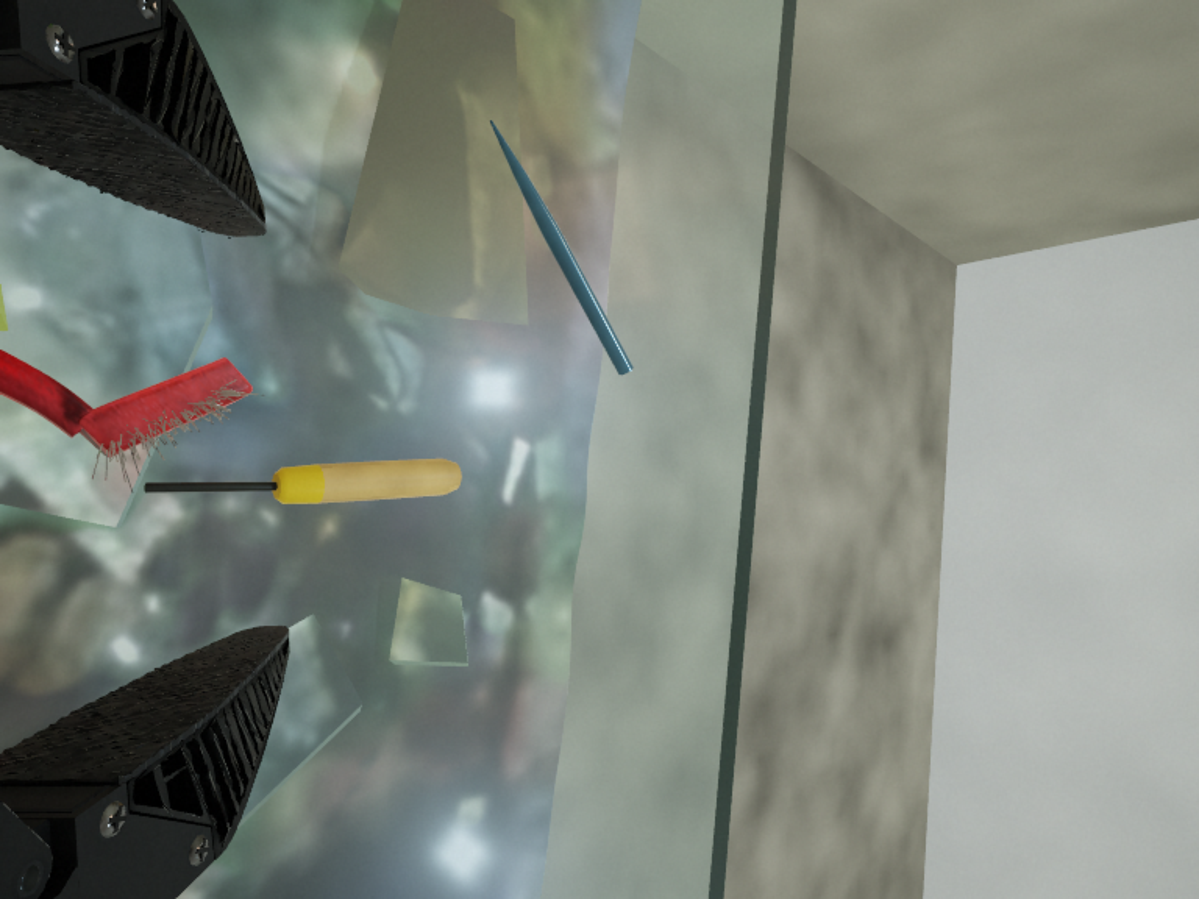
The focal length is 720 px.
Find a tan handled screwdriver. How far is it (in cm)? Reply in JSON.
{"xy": [436, 476], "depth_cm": 25.0}
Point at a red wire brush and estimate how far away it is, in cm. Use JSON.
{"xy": [100, 428], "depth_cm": 18.2}
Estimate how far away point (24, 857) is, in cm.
9.0
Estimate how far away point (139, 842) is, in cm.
11.0
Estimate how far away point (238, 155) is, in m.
0.150
